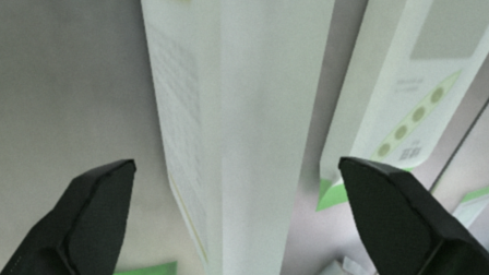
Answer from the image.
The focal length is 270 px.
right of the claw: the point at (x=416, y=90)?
Yes.

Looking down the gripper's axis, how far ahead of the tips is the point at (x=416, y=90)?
Approx. 14.3 cm.

